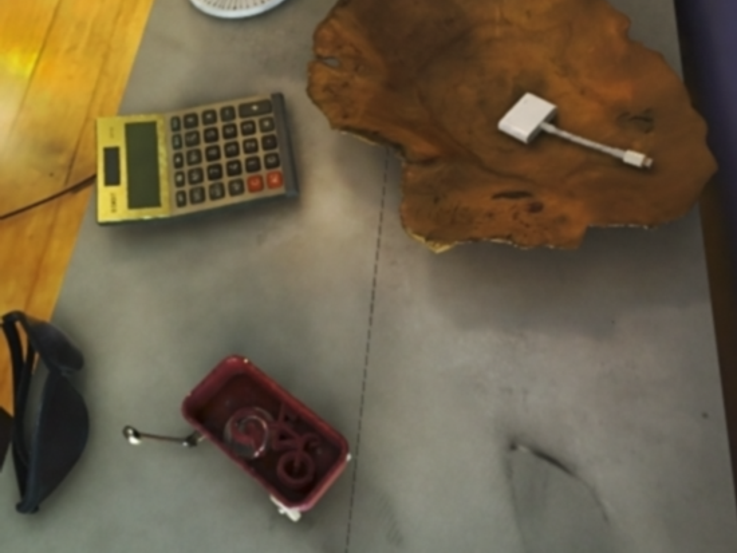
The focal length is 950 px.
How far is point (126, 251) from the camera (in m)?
0.680
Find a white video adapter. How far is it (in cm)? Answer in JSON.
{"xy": [533, 114], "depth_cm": 69.4}
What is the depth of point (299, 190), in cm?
69.8
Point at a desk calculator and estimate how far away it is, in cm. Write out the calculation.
Location: (176, 176)
Endpoints: (96, 176), (291, 148)
Size in the image = sqrt((291 - 96)^2 + (176 - 148)^2) = 197 px
True size ≈ 14.1 cm
Distance from the camera = focal length * true size / size in the image = 950 * 14.1 / 197 = 68.0 cm
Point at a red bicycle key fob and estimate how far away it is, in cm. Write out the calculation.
Location: (265, 426)
Endpoints: (234, 413), (313, 459)
Size in the image = sqrt((313 - 234)^2 + (459 - 413)^2) = 91 px
True size ≈ 5.3 cm
Distance from the camera = focal length * true size / size in the image = 950 * 5.3 / 91 = 55.3 cm
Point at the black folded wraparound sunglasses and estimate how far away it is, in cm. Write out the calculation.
Location: (51, 437)
Endpoints: (40, 318), (54, 488)
Size in the image = sqrt((54 - 40)^2 + (488 - 318)^2) = 171 px
True size ≈ 10.8 cm
Distance from the camera = focal length * true size / size in the image = 950 * 10.8 / 171 = 60.0 cm
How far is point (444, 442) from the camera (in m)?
0.578
